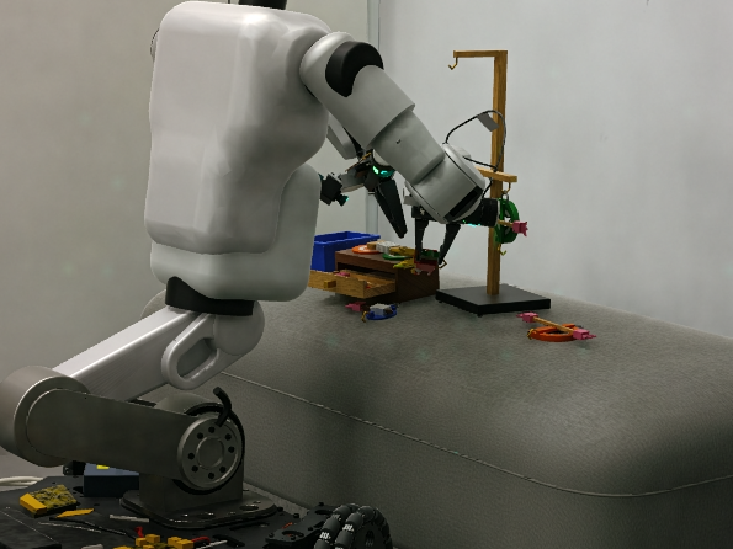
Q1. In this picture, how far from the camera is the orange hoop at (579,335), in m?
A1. 2.67 meters

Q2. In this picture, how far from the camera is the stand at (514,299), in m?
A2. 2.87 meters

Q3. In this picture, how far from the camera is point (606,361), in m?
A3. 2.61 meters

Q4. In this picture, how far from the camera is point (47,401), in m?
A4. 2.49 meters

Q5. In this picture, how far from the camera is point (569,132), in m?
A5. 3.37 meters

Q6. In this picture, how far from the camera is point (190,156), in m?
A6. 2.58 meters

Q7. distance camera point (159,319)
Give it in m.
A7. 2.62 meters

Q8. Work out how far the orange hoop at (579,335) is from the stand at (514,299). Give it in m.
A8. 0.22 meters

